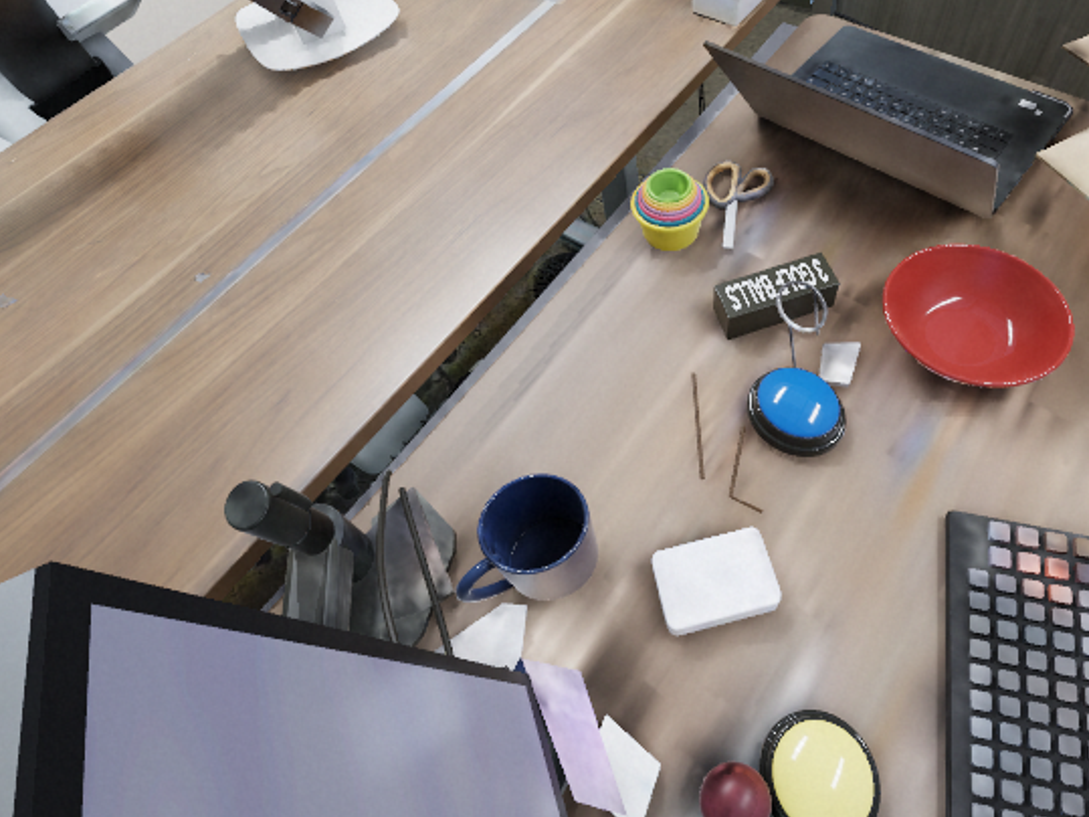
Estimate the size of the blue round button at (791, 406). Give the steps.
Real size ≈ 9.4 cm
Edges: (760, 376), (833, 448)
Size in the image = √((833 - 760)² + (448 - 376)²) = 103 px
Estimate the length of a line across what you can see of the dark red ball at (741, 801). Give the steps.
Real size ≈ 5.0 cm
Edges: (699, 801), (771, 801)
Size in the image = 771 - 699 = 72 px
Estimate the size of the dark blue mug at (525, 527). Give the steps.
Real size ≈ 10.2 cm
Edges: (524, 475), (527, 596)
Size in the image = √((527 - 524)² + (596 - 475)²) = 121 px
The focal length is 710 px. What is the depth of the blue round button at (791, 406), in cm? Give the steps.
Depth = focal length · real size / size in the image = 710 · 9.4 / 103 = 64.8 cm
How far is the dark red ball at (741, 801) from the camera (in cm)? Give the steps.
Depth = focal length · real size / size in the image = 710 · 5.0 / 72 = 49.3 cm
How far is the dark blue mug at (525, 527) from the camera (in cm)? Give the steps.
Depth = focal length · real size / size in the image = 710 · 10.2 / 121 = 59.9 cm
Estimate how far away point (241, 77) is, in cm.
100.9
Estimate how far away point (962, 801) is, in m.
0.502
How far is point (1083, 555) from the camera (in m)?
0.578
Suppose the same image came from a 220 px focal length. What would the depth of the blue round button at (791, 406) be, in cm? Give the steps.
Depth = focal length · real size / size in the image = 220 · 9.4 / 103 = 20.1 cm
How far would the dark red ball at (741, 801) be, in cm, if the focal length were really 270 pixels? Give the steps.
Depth = focal length · real size / size in the image = 270 · 5.0 / 72 = 18.8 cm
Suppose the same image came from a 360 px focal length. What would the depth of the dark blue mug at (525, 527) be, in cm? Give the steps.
Depth = focal length · real size / size in the image = 360 · 10.2 / 121 = 30.3 cm
